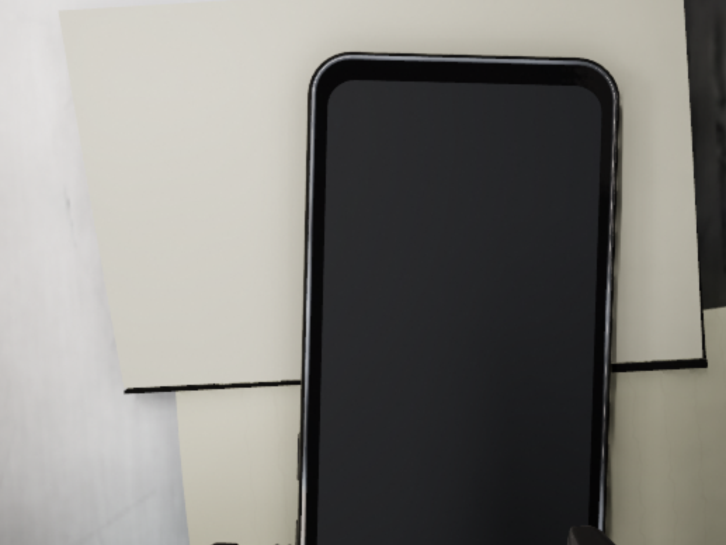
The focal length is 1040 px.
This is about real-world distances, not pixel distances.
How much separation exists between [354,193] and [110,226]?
0.07 m

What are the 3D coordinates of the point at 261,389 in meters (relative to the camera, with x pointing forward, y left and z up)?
(0.274, 0.026, -0.031)

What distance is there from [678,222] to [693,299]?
0.02 metres

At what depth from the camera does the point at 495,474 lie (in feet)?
0.86

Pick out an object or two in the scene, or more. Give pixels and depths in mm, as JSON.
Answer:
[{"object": "black smartphone", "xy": [471, 423], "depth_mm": 262}]

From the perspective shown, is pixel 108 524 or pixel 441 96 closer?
pixel 441 96

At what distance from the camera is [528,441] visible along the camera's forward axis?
0.26 metres

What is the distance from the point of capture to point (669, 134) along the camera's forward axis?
26.7 centimetres

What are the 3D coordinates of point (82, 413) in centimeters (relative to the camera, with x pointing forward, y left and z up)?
(28.2, 7.5, -3.8)

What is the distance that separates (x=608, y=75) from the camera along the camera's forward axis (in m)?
0.26

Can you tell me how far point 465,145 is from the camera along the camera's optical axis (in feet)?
0.85

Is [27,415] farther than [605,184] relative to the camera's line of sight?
Yes

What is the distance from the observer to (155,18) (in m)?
0.27

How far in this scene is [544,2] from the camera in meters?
0.27

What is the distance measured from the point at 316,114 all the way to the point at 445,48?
0.126 feet

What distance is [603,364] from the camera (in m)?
0.26

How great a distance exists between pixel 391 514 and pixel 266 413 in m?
0.04
